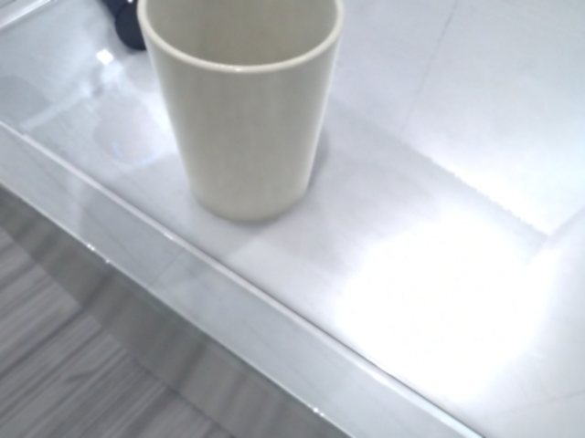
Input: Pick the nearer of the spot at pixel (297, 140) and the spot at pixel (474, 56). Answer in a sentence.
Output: The nearer one is the spot at pixel (297, 140).
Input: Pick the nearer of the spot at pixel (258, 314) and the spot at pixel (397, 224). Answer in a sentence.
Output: The nearer one is the spot at pixel (258, 314).
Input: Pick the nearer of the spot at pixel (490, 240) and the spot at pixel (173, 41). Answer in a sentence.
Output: The nearer one is the spot at pixel (173, 41).
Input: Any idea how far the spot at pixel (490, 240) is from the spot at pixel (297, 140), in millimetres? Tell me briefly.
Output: About 139 mm apart.
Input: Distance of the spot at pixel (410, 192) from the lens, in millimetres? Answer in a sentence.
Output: It's about 266 mm away.
